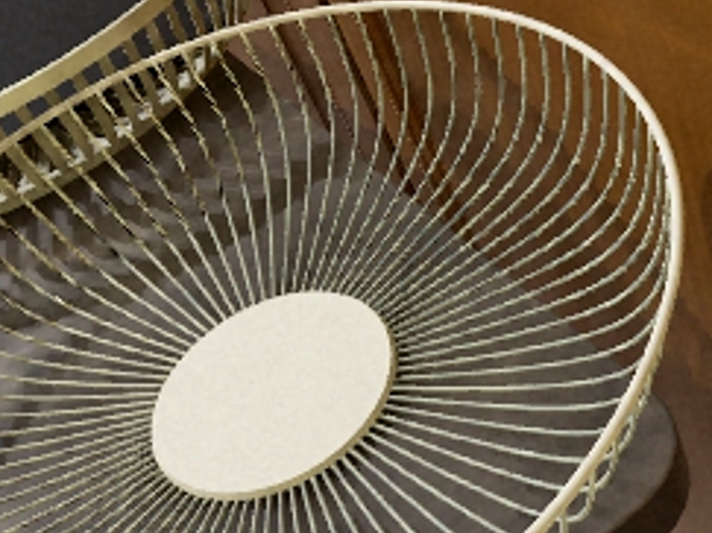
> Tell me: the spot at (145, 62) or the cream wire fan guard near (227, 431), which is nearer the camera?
The cream wire fan guard near (227, 431)
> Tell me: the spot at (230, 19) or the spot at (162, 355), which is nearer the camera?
The spot at (162, 355)
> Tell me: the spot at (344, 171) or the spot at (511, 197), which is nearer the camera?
The spot at (344, 171)
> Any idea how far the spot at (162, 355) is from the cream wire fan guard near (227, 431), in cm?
4.6 cm
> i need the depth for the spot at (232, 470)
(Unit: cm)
31.8 cm
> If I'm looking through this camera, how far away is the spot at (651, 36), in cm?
35.0 cm
